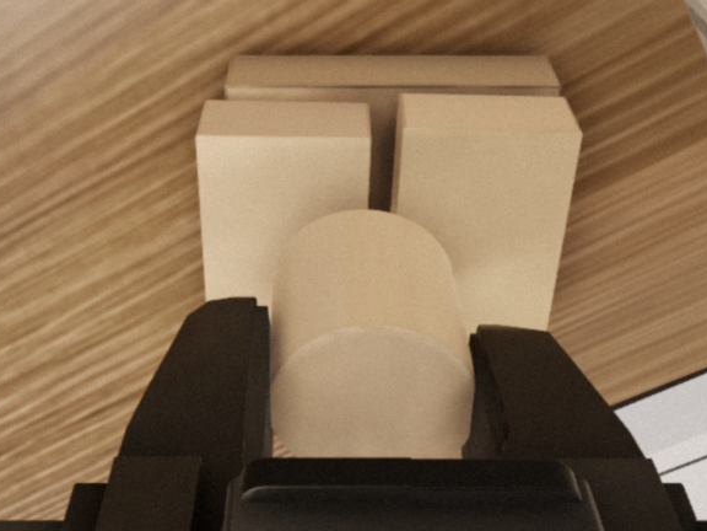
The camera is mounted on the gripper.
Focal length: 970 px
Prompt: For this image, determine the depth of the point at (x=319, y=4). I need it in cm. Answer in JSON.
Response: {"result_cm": 17.8}

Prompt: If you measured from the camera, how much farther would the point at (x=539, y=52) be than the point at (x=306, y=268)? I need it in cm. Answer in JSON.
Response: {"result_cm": 4.3}

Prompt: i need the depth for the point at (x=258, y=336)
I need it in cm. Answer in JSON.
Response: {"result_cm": 13.2}

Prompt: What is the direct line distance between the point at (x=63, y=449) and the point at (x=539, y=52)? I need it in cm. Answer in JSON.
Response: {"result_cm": 14.7}

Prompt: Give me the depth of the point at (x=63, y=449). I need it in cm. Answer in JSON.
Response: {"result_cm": 23.8}

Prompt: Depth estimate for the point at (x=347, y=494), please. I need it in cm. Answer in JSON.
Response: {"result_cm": 7.2}

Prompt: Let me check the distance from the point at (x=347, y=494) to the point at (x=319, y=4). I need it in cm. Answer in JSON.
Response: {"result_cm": 12.5}

